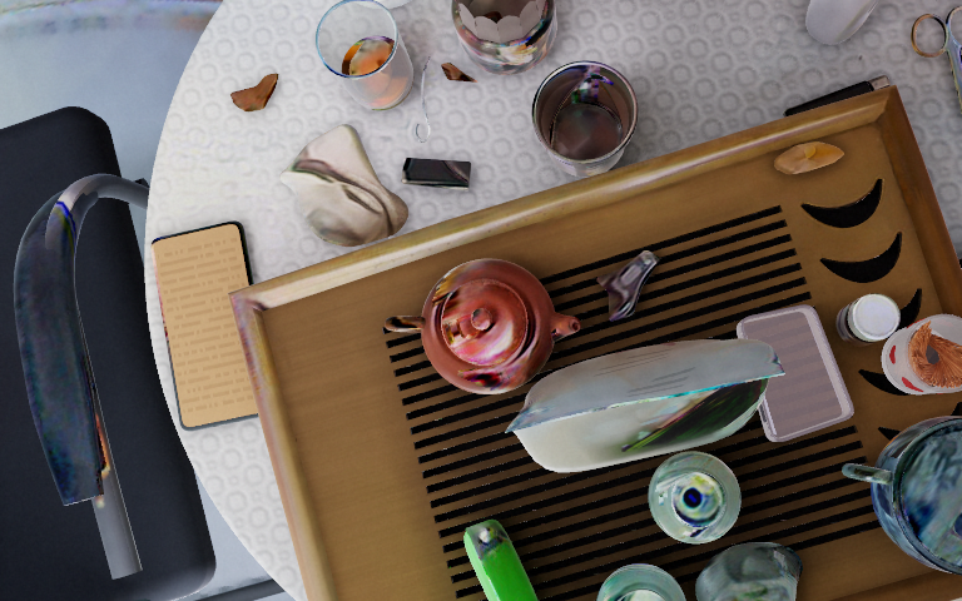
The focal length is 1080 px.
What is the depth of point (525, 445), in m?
0.599
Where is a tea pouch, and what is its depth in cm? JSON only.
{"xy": [586, 426], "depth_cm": 58.1}
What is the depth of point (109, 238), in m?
1.088
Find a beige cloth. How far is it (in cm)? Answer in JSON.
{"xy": [332, 165], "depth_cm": 81.2}
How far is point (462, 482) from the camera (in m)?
0.743
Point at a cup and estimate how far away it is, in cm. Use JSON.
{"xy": [593, 125], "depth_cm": 79.9}
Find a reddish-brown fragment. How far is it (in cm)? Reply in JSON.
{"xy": [252, 95], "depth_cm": 83.1}
